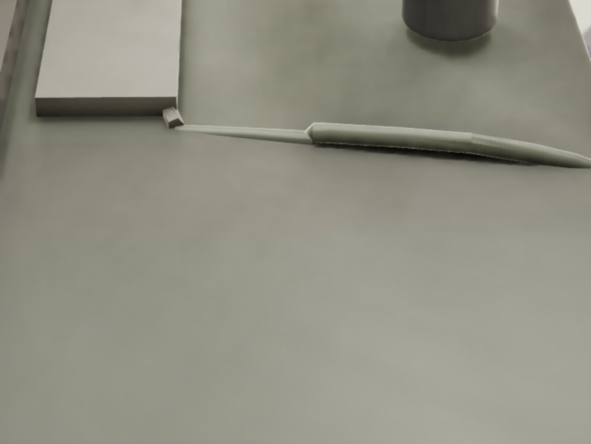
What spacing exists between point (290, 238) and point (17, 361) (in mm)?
72

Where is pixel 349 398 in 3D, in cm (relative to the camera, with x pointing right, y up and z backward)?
(1.1, -3.6, -32.5)

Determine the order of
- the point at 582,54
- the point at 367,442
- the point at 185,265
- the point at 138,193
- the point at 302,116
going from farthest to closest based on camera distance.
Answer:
the point at 582,54, the point at 302,116, the point at 138,193, the point at 185,265, the point at 367,442

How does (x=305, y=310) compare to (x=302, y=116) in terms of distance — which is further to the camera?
(x=302, y=116)

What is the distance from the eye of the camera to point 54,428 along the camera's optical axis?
0.316 meters

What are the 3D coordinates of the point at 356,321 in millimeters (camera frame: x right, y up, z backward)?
(13, -21, -346)

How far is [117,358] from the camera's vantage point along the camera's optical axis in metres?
0.334

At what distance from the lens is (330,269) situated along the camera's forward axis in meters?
0.361

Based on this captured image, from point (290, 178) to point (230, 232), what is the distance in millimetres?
27

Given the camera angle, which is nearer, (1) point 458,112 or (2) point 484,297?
(2) point 484,297

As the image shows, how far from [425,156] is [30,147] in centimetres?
9.9

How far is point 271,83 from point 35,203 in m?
0.080

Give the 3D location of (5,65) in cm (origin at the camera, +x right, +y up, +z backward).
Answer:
(-7.5, 4.1, -41.4)

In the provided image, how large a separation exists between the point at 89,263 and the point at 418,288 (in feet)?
0.244

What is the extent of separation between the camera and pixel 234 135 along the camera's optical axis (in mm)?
405

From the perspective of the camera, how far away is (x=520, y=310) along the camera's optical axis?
0.350 m

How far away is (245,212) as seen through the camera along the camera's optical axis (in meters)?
0.378

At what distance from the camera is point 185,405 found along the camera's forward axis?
1.059ft

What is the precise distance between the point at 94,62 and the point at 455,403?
153 mm

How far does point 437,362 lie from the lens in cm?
33.5

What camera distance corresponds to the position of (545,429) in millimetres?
319

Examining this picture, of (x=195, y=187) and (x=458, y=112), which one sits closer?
(x=195, y=187)

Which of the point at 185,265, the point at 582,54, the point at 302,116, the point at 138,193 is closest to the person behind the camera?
the point at 185,265
